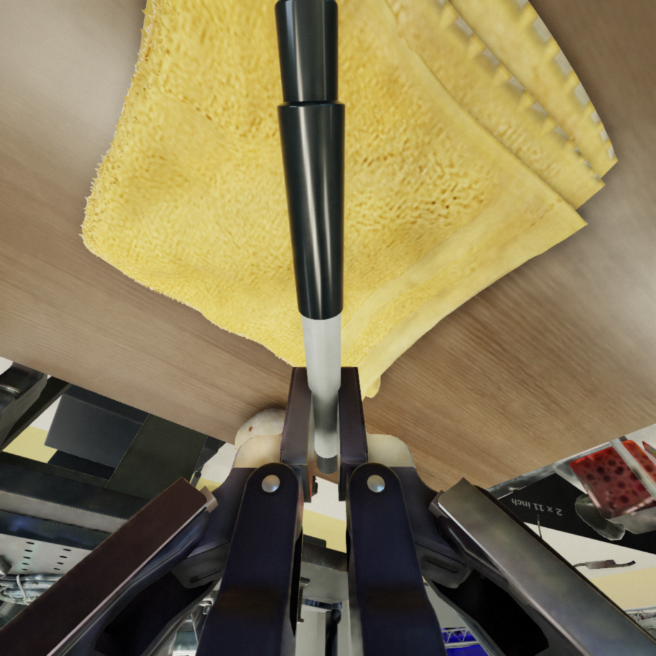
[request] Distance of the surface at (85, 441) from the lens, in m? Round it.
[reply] Approximately 0.93m.
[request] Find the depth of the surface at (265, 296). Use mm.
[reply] 144mm, roughly.
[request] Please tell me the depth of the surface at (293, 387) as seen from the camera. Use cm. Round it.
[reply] Its depth is about 9cm.
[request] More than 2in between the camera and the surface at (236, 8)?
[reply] yep
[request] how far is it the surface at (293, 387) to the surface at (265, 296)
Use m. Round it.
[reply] Straight line: 0.07m.
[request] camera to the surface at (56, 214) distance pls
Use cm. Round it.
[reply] Around 14cm.
